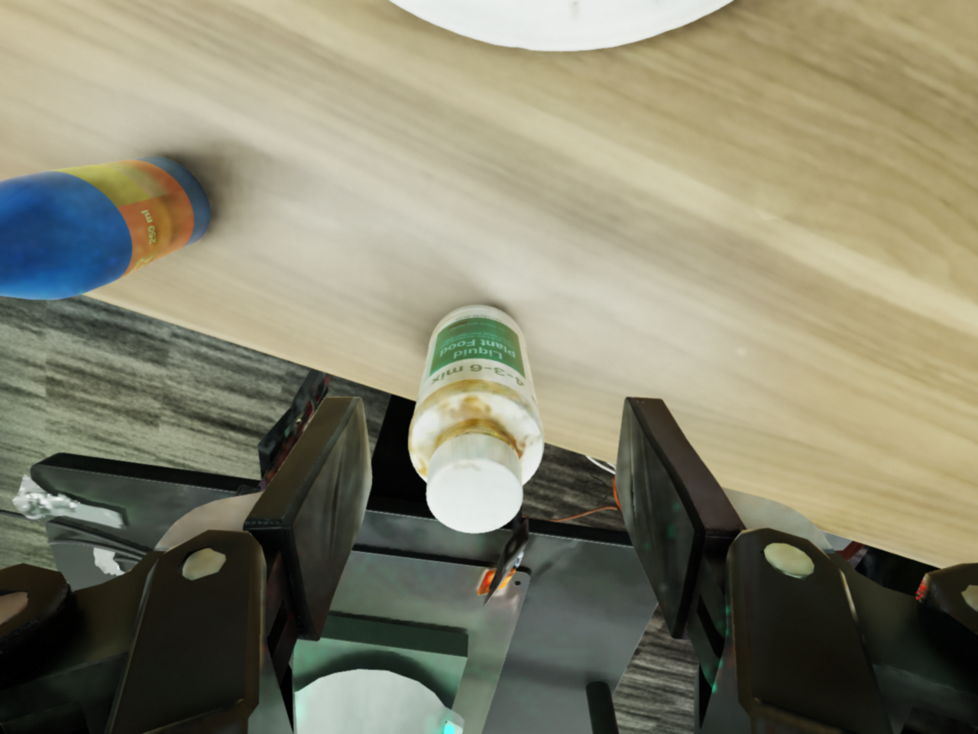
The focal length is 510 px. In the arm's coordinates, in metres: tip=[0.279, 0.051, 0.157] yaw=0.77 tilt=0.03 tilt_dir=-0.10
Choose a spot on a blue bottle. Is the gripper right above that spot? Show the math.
Blue bottle: at (121, 235)
Where the gripper would land: (485, 271)
Error right in the picture ≈ -0.104 m
Error up in the picture ≈ 0.027 m
Picture right, in the arm's axes = (cos(yaw), sin(yaw)) = (cos(0.77), sin(0.77)) = (0.718, 0.696)
Picture up, in the arm's axes = (-sin(yaw), cos(yaw)) = (-0.696, 0.718)
Move = error right × picture right + error up × picture up = -0.104 × (0.718, 0.696) + 0.027 × (-0.696, 0.718) = (-0.093, -0.053) m
New position = tip + move = (0.279, 0.051) + (-0.093, -0.053) = (0.186, -0.002) m
Length of the move = √((-0.093)² + (-0.053)²) = 0.107 m
Lined up (within 0.02 m)? 0.107 ≥ 0.02, so no
